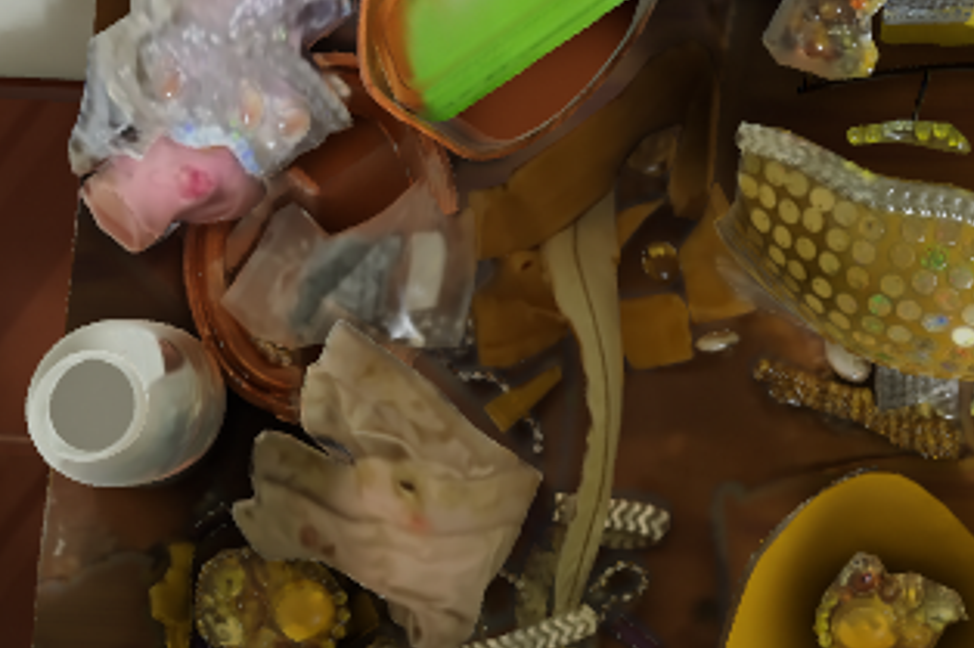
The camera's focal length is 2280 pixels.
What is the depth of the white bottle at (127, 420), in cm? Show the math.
Actual size: about 7.4 cm
Edge pixels: (127, 320), (127, 486)
Size in pixels = 486 - 320 = 166 px
Depth = focal length * actual size / size in pixels = 2280 * 7.4 / 166 = 101.6 cm
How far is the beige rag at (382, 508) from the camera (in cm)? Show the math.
Actual size: about 9.2 cm
Edge pixels: (340, 570), (454, 406)
Size in pixels = sqrt((454 - 340)^2 + (570 - 406)^2) = 200 px
Depth = focal length * actual size / size in pixels = 2280 * 9.2 / 200 = 104.9 cm
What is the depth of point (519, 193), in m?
1.095
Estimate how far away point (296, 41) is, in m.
1.095
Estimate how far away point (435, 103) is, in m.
1.032
